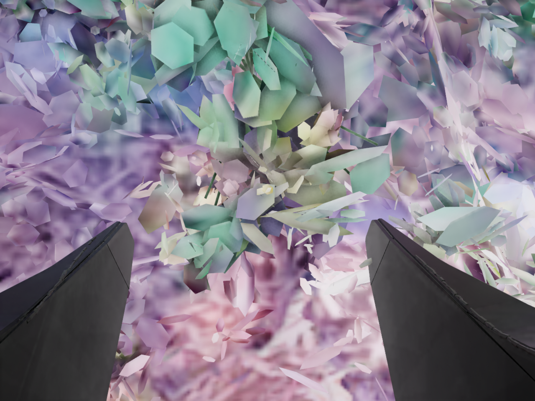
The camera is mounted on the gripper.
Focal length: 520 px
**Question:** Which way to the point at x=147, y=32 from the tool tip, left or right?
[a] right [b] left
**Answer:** [b] left

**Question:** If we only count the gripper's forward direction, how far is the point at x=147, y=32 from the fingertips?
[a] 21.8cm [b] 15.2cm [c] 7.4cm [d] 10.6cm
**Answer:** [d] 10.6cm

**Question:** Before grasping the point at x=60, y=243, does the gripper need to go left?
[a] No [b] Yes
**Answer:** [b] Yes

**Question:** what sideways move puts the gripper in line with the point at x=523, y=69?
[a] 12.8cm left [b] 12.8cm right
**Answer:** [b] 12.8cm right

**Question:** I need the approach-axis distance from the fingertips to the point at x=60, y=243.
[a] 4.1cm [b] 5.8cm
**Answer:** [b] 5.8cm

